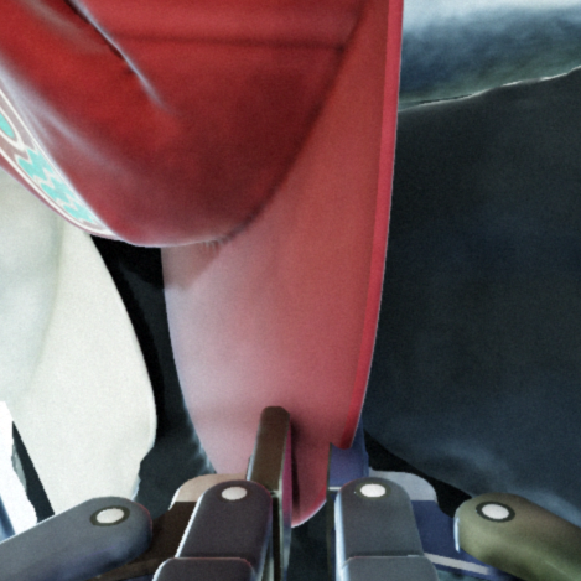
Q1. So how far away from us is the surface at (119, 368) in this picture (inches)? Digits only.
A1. 9.8

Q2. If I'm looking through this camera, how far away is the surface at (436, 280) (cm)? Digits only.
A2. 15.0

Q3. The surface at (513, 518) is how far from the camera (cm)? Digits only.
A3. 9.8

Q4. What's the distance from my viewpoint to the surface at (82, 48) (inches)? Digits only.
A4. 4.9

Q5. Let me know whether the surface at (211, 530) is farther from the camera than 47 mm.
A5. yes

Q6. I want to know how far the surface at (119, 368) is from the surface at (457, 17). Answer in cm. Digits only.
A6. 17.3

